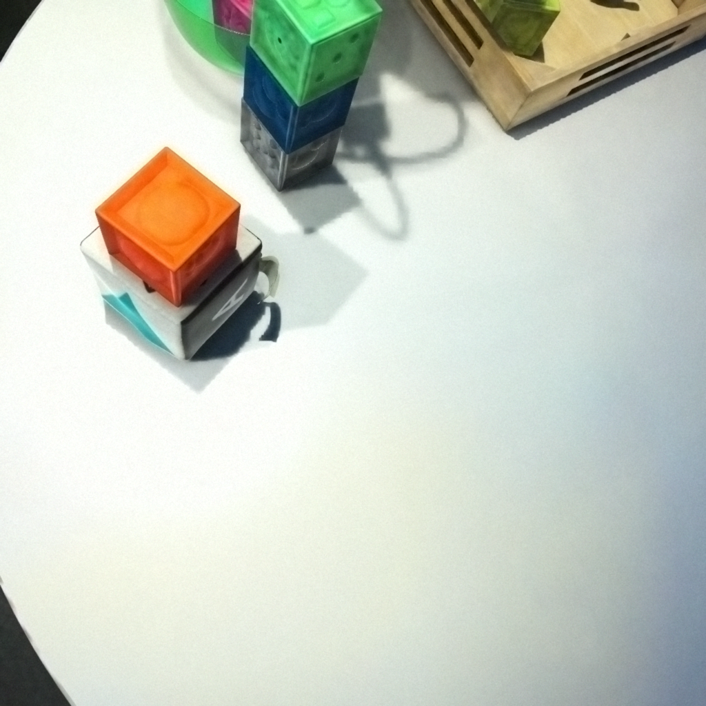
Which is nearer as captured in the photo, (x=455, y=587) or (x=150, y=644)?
(x=150, y=644)

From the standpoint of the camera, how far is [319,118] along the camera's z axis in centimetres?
42.9

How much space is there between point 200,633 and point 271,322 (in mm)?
213

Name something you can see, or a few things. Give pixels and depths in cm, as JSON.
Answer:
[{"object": "red-orange block", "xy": [140, 230], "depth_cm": 32.6}, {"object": "blue block", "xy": [270, 112], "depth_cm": 42.8}, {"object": "grey block", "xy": [294, 165], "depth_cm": 47.3}]

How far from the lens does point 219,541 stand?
407mm

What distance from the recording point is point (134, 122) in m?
0.48

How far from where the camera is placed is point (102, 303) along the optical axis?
1.434 ft

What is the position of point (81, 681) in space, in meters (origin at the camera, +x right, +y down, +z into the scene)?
(-0.161, 0.194, 0.368)

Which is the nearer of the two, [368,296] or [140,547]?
[140,547]

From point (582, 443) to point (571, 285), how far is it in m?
0.13

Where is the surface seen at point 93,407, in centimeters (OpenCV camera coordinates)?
(-17.3, 3.7, 41.5)

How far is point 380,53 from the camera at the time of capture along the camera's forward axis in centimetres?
55.5

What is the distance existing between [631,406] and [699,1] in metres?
0.42

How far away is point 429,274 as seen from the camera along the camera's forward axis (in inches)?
19.65

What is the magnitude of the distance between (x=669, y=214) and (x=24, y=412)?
556 mm

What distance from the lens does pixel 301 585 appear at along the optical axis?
410mm

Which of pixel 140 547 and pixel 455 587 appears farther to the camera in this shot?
pixel 455 587

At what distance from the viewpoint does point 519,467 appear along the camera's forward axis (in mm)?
466
